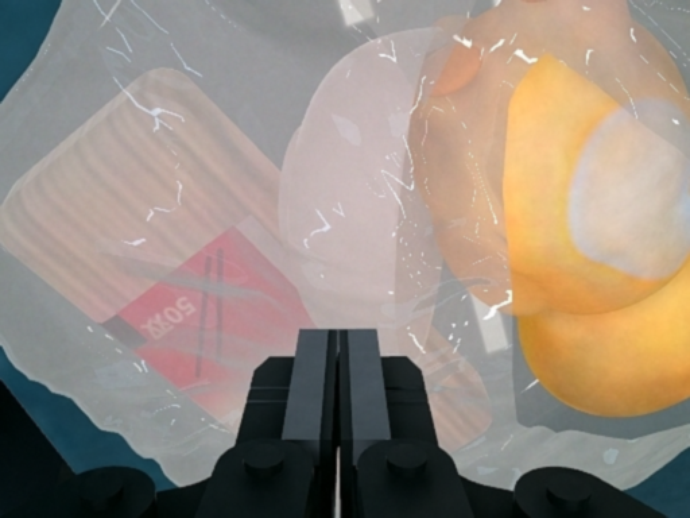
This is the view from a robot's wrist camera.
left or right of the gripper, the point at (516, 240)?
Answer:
Right.
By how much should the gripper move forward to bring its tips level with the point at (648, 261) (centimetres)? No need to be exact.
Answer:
Approx. 14 cm.
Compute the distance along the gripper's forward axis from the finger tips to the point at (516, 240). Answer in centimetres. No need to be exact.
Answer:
Approx. 13 cm.
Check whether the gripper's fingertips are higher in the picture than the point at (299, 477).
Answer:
Yes.
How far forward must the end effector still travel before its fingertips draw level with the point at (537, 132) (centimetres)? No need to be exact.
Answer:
Approx. 12 cm.
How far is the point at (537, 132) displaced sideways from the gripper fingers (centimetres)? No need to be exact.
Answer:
6 cm right.
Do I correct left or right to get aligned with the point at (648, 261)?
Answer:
Right.
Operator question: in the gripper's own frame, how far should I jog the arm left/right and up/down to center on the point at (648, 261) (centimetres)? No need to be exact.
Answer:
11 cm right / 3 cm down.
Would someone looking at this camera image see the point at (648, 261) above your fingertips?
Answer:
Yes.
